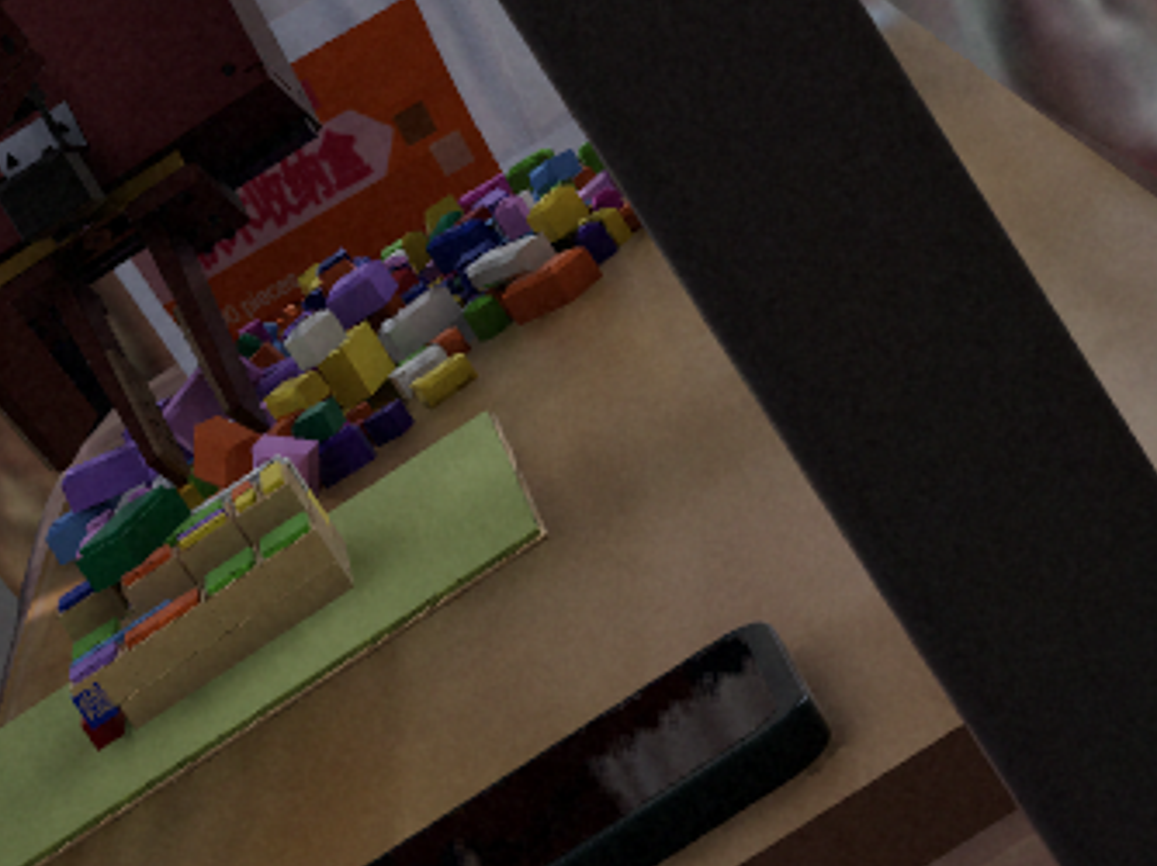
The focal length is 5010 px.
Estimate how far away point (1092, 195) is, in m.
1.129
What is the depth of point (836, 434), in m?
0.549
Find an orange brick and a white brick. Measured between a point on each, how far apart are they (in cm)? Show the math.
Orange brick: at (535, 296), depth ≈ 143.8 cm
White brick: at (507, 268), depth ≈ 144.8 cm
Difference across the image ≈ 1.2 cm
Depth difference = 144.8 - 143.8 = 1.0 cm
Straight-line distance = sqrt(difference across the image^2 + depth difference^2) = sqrt(1.2^2 + 1.0^2) = 1.6 cm
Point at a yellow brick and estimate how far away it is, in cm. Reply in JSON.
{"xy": [355, 382], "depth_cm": 144.3}
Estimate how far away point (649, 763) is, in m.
0.866
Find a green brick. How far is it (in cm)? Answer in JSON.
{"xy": [147, 517], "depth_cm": 125.7}
